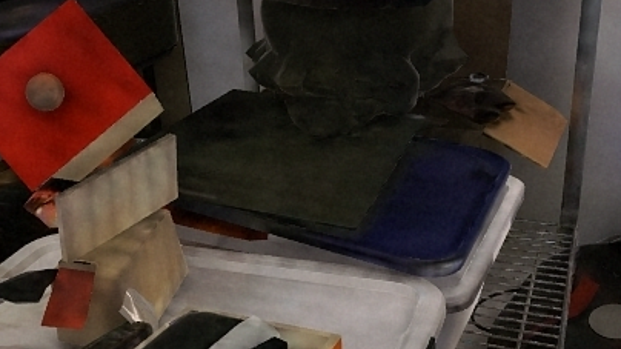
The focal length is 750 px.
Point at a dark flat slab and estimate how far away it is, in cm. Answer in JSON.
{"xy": [260, 183], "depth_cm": 79.8}
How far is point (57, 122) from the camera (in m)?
0.544
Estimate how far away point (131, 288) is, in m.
0.620
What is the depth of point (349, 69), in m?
0.847
